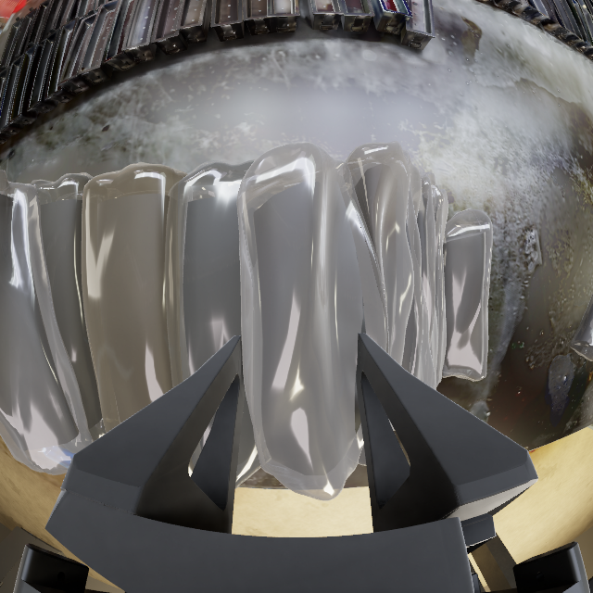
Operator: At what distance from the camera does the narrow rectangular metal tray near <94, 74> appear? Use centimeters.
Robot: 20.2 centimeters.
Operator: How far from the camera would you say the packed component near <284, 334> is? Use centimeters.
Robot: Maybe 8.4 centimeters.
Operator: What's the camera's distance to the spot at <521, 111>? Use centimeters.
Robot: The depth is 23.1 centimeters.
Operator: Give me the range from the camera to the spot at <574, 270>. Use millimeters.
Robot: Looks like 256 millimeters.
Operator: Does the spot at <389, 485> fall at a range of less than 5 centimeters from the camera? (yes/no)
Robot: No
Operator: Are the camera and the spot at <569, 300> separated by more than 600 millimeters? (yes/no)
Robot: No
